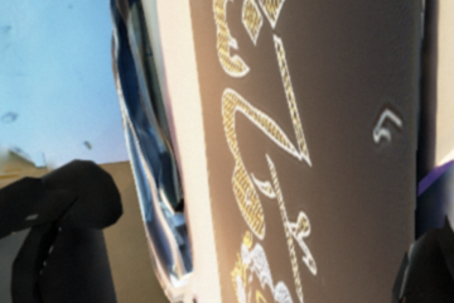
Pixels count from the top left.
The arm's lateral step to align the jaws with the spot at (313, 114) is 0.5 in to the right.
Counting only the direction the gripper points, the spot at (352, 296) is ahead of the jaw tips by 2.0 in.
Taken left-right from the claw, the spot at (352, 296) is located 1.0 in to the right.
Only counting the approach direction, the spot at (313, 114) is forward of the fingertip plane by 3.6 in.
The spot at (357, 124) lies roughly 2.6 in from the fingertips.
